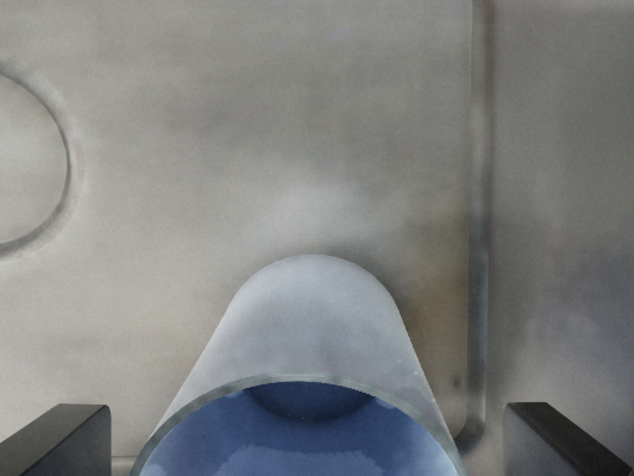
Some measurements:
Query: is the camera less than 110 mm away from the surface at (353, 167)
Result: no
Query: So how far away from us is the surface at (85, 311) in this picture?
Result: 165 mm
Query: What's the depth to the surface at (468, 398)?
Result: 170 mm
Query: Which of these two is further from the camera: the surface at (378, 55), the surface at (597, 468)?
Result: the surface at (378, 55)
